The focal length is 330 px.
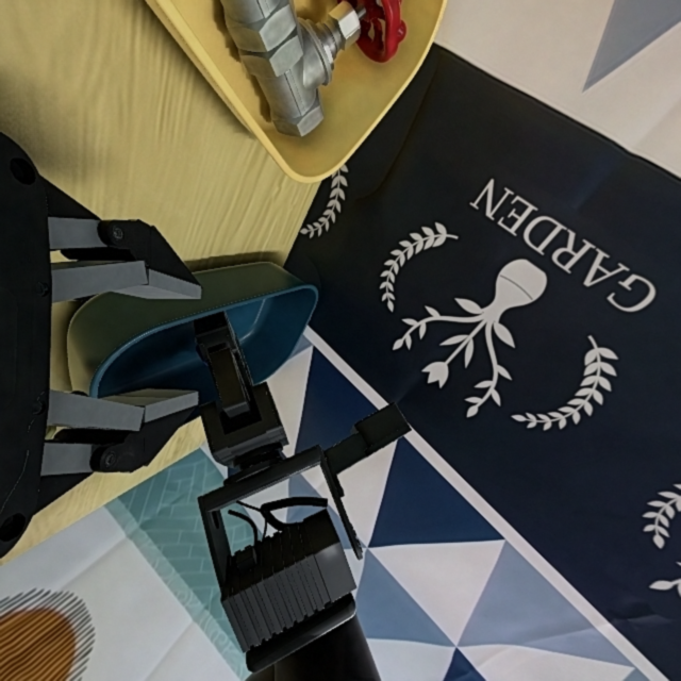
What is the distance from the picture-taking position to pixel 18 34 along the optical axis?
0.14m

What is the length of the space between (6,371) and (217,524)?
244mm

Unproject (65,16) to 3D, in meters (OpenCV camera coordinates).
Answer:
(-0.124, -0.146, 0.149)

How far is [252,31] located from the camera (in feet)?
0.58

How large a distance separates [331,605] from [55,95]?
0.35 m

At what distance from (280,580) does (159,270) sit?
0.21 meters

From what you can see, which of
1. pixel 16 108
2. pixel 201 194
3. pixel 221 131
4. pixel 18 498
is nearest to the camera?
pixel 18 498

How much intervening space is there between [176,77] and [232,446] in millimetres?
239

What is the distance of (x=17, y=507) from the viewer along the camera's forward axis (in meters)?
0.06

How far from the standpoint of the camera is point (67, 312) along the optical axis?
245 mm

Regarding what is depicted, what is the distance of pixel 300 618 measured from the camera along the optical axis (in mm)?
226

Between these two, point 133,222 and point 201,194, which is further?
point 201,194

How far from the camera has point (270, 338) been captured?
0.46 meters

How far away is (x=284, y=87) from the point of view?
211 millimetres

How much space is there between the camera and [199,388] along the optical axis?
389 mm

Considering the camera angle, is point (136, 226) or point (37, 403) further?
point (136, 226)

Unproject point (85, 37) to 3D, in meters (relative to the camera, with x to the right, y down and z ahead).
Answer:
(-0.122, -0.144, 0.158)
